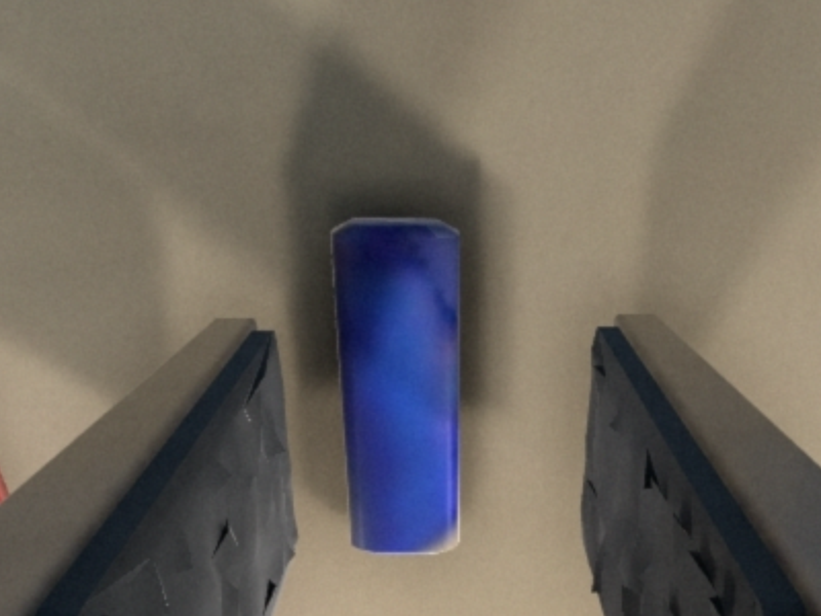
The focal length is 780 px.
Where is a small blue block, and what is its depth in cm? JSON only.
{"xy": [388, 421], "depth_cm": 8.4}
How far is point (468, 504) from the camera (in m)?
0.096
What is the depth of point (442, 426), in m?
0.085
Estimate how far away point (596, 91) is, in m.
0.077
